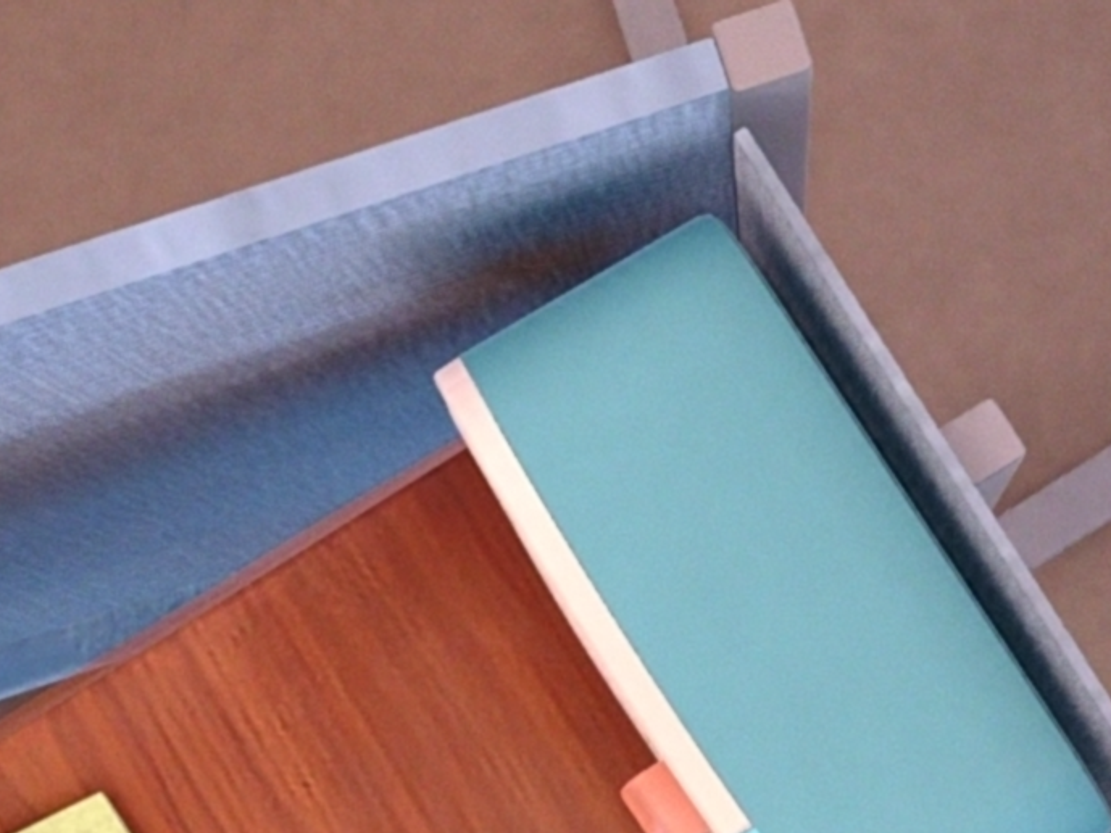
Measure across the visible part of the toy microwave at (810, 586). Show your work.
Actual span ~ 10.5 cm
Opposite edges: (624, 709), (920, 514)
Apparent span = sqrt((920 - 624)**2 + (709 - 514)**2) = 354 px
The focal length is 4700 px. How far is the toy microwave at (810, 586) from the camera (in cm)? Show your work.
Distance from the camera = focal length * actual span / apparent span = 4700 * 10.5 / 354 = 139.4 cm
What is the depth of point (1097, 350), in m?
2.263
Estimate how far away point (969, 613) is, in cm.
138.7
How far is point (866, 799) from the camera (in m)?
1.384
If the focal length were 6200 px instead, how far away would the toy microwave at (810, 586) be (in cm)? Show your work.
Distance from the camera = focal length * actual span / apparent span = 6200 * 10.5 / 354 = 183.9 cm
